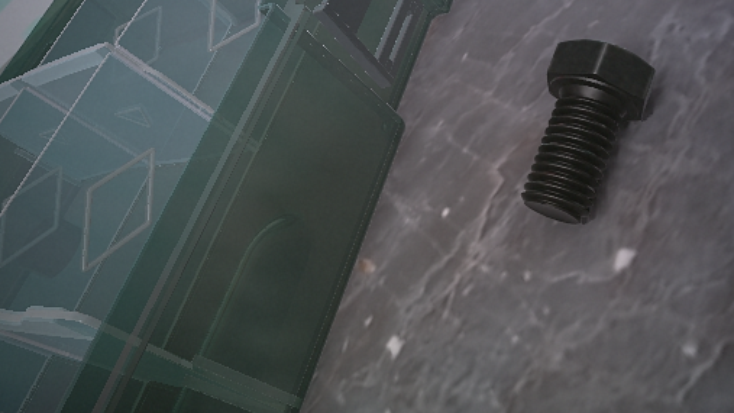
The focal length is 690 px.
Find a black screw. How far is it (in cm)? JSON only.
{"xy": [608, 78], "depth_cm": 12.8}
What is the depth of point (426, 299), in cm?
14.9
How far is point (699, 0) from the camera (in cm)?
14.9
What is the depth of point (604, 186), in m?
0.137
